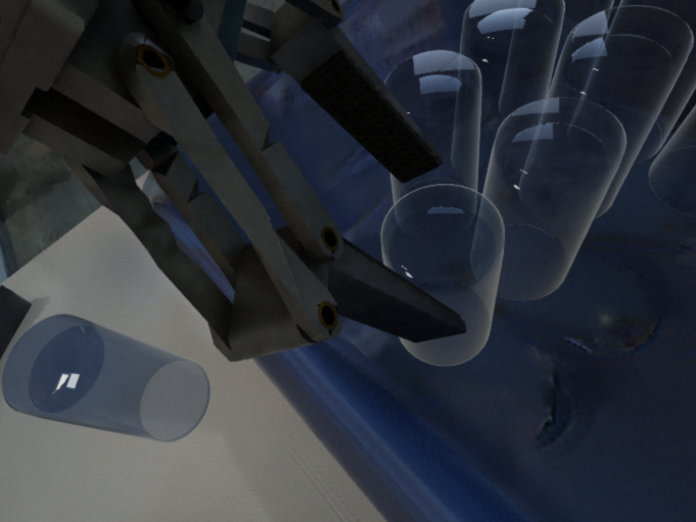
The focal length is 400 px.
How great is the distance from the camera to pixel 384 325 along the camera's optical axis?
140 millimetres

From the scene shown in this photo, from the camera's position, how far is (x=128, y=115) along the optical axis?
0.07 meters

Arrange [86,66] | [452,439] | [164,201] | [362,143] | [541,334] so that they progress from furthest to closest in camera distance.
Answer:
[541,334] > [452,439] > [164,201] > [362,143] > [86,66]

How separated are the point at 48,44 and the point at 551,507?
0.931ft

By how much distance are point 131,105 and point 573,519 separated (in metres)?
0.28

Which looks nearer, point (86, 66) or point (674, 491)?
point (86, 66)

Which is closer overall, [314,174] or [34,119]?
[34,119]

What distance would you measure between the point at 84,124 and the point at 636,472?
11.51 inches

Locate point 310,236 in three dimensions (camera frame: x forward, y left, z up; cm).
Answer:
(8.6, 0.9, 0.5)

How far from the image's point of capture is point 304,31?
0.440 ft

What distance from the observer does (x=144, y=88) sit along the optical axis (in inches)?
2.45

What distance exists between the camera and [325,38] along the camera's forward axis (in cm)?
13.6

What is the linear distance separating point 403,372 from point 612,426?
12.1cm

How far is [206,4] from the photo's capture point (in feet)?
0.29

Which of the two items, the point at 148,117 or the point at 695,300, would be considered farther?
the point at 695,300

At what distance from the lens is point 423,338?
0.16m

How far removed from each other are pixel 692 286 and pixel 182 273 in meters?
0.31

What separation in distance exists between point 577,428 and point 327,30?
0.25 meters

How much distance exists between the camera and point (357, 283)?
0.10 m

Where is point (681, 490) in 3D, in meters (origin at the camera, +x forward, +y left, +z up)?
(0.221, -0.172, -0.120)

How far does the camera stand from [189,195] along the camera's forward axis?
96 millimetres

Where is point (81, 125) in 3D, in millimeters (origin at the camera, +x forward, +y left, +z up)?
(72, 50, 25)

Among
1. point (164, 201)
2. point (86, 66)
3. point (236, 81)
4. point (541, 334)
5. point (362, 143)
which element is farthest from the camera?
point (541, 334)
